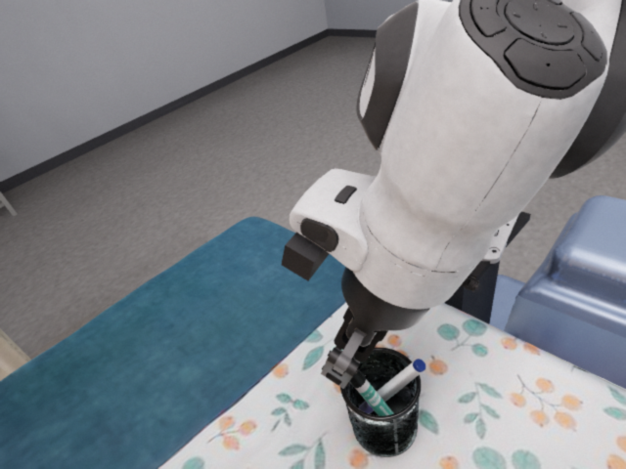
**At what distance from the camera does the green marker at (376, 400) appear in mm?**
475 millimeters.

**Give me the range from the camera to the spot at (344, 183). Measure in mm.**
310 millimeters.

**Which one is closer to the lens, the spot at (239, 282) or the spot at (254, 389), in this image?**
The spot at (254, 389).

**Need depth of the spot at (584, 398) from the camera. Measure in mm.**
507 millimeters.

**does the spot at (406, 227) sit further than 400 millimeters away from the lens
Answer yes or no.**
No.

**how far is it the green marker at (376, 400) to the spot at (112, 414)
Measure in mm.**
392 millimeters.

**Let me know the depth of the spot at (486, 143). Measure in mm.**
180 millimeters.

